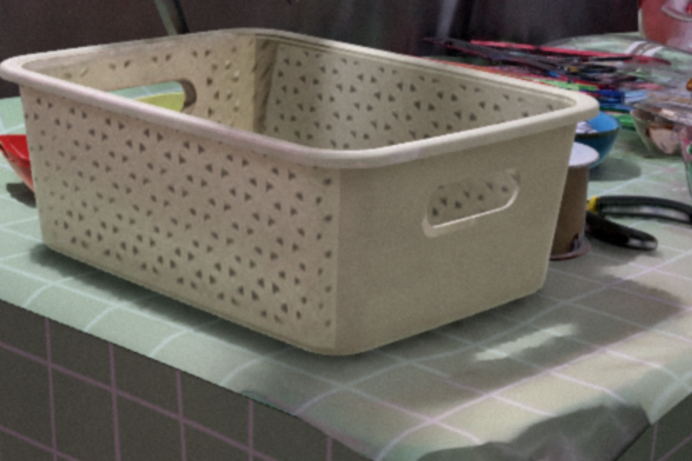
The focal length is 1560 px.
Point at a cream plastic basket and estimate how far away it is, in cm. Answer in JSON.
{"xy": [398, 228], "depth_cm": 71.5}
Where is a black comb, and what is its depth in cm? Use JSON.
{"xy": [493, 54], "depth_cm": 131.6}
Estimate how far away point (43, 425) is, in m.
0.82
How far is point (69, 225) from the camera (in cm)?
83.6
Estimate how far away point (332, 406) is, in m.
0.67
